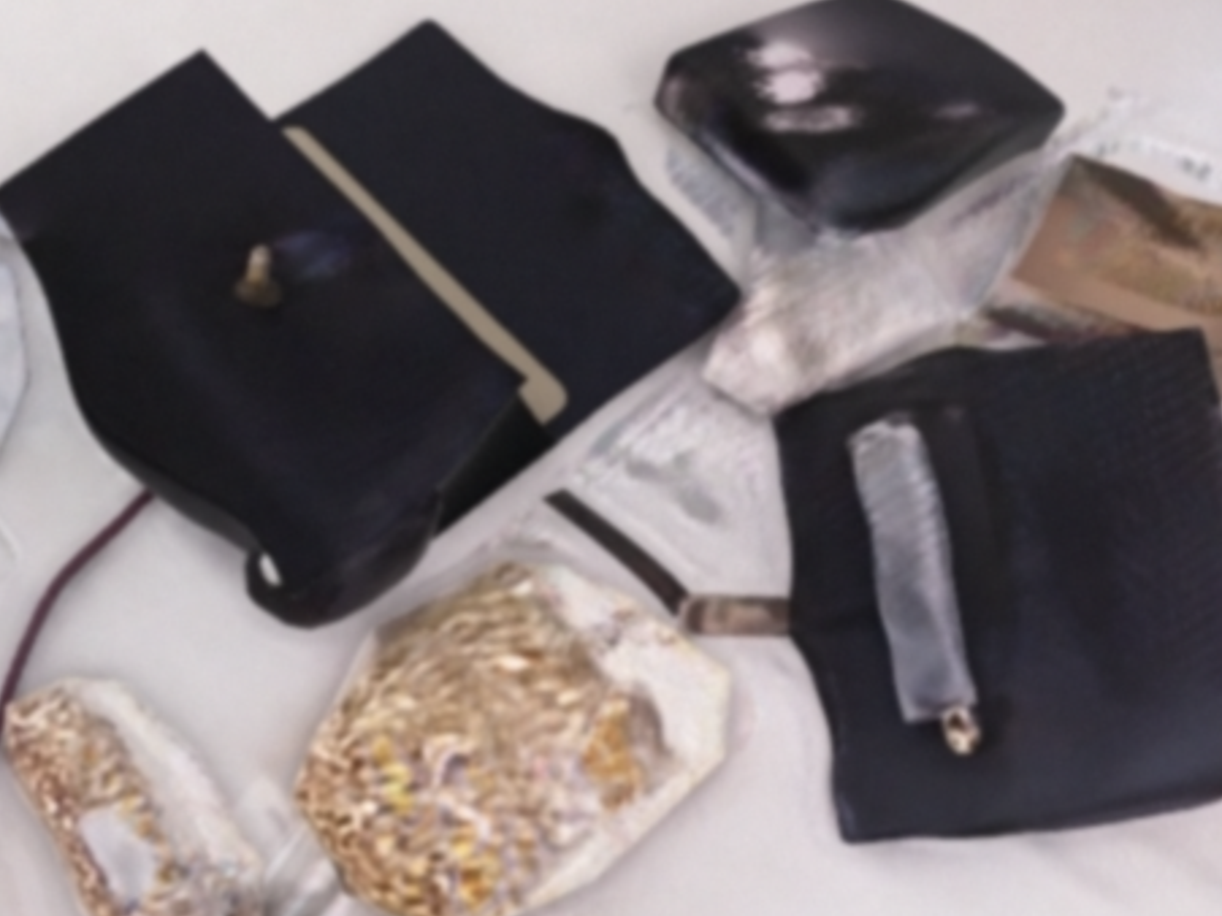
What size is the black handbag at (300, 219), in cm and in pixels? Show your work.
Actual size ~ 25.7 cm
Endpoints: (175, 65), (511, 479)
Apparent size = sqrt((511 - 175)**2 + (479 - 65)**2) = 533 px
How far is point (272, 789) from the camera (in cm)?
43.4
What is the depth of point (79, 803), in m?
0.39
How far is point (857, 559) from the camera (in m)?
0.52
